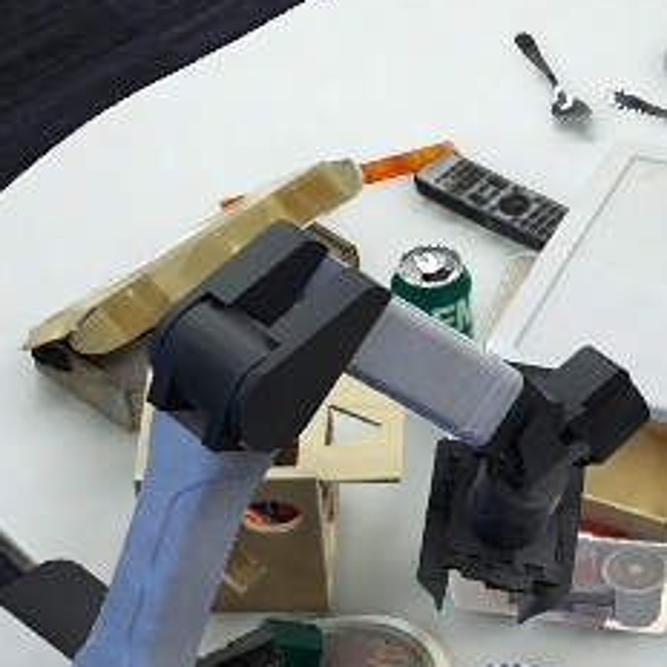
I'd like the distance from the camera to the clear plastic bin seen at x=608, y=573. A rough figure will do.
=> 2.5 m.
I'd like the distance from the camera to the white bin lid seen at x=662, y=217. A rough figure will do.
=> 2.8 m.
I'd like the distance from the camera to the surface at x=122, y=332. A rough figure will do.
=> 2.7 m.
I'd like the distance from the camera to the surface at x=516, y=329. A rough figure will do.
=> 2.7 m.
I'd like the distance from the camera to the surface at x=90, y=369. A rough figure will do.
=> 2.8 m.
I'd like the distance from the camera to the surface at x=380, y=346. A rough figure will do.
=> 2.1 m.
